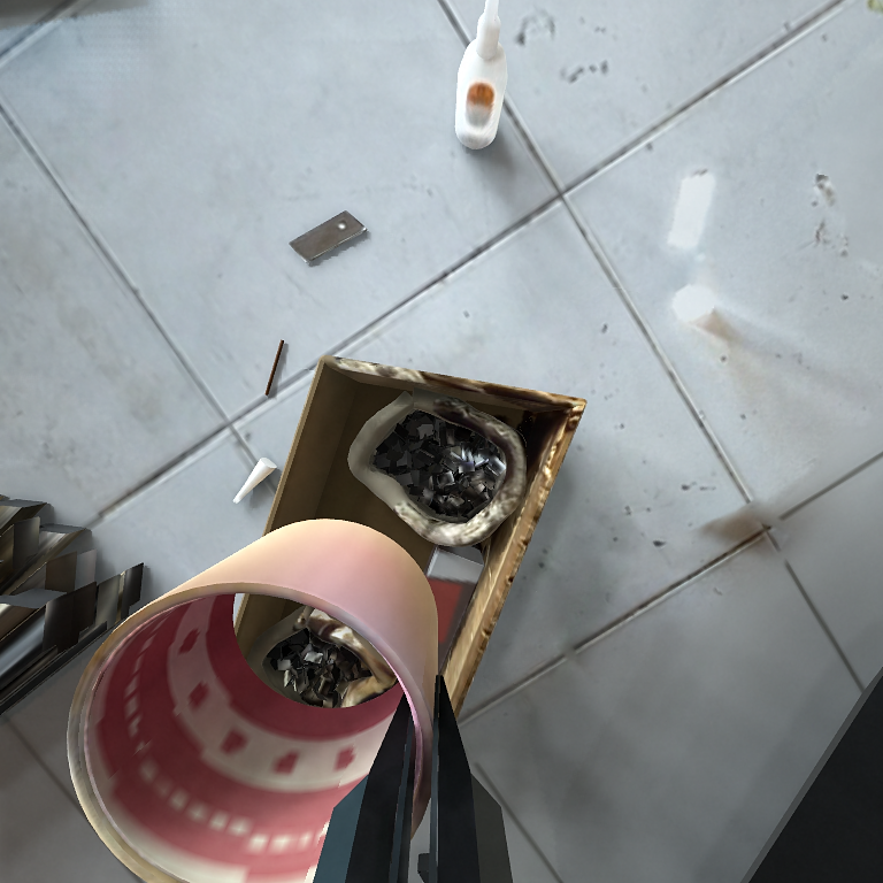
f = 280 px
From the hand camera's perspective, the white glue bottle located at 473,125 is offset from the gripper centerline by 27.2 centimeters up.
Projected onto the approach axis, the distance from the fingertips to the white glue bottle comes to 11.6 centimeters.
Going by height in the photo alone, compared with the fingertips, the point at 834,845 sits lower.
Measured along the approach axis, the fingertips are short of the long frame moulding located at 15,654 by 8.0 centimeters.
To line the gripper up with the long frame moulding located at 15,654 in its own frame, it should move 25.4 centimeters to the left and 6.3 centimeters down.
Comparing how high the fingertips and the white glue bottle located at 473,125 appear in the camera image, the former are lower.
